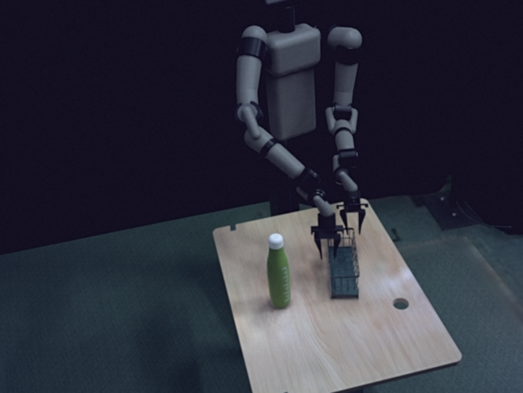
Query: Would a 0.04 m slot accommodate the green bottle near (282, 284) widthwise? Format: JSON
Result: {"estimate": false}
Query: Please determine how far apart the dark gray wire basket near (347, 284) and the green bottle near (282, 284) are. Answer in metres. Roughly is fine. Format: JSON
Result: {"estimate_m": 0.2}
